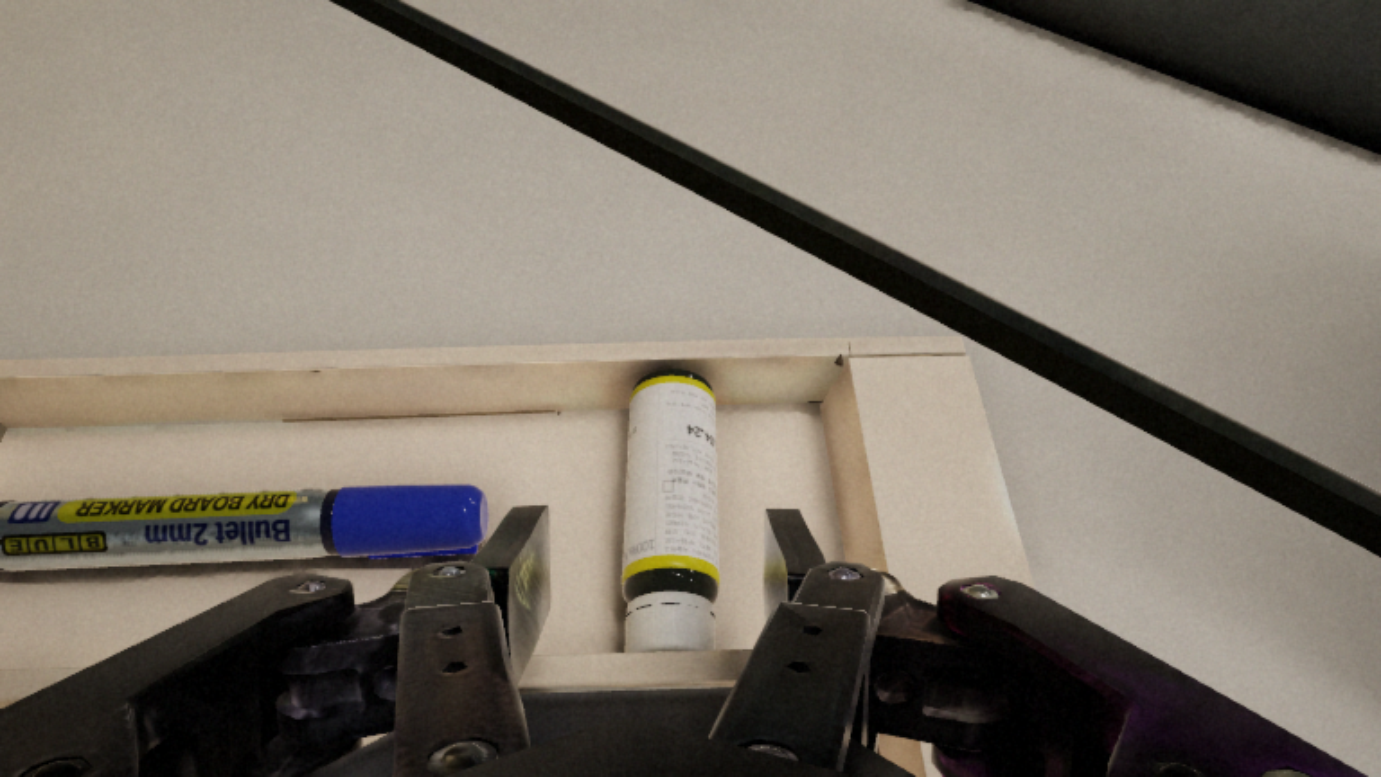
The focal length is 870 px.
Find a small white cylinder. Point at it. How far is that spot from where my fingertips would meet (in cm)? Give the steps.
Where the fingertips would meet: pixel (657, 552), depth ≈ 17.6 cm
Small white cylinder: pixel (662, 533), depth ≈ 21.0 cm
Ahead = object depth - fingertip depth = 21.0 - 17.6 = 3.4 cm
Right of the fingertips ≈ 0.0 cm
Down from the fingertips ≈ 0.2 cm
Total distance = sqrt(ahead^2 + right^2 + down^2) = sqrt(3.4^2 + 0.0^2 + 0.2^2) = 3.4 cm
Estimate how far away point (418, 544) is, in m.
0.22
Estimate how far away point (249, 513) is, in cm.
21.9
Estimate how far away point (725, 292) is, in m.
0.29
